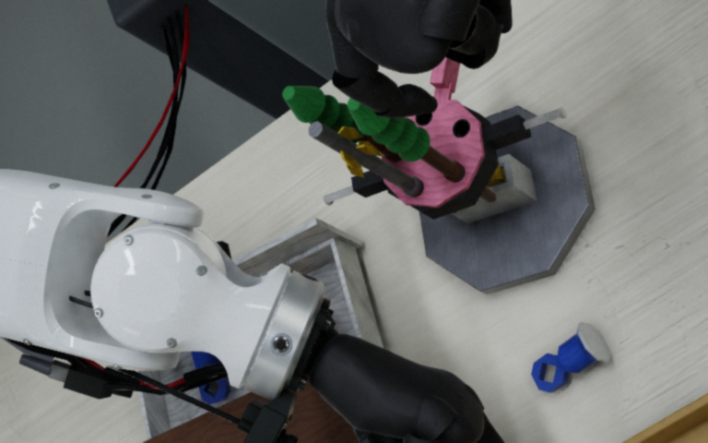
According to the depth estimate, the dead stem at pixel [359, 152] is 0.832 metres from the camera.
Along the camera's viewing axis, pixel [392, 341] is 1.030 metres out.
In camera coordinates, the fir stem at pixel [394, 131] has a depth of 0.803 metres.
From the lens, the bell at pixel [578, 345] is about 0.924 metres away.
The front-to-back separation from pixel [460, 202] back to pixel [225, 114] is 1.263 metres.
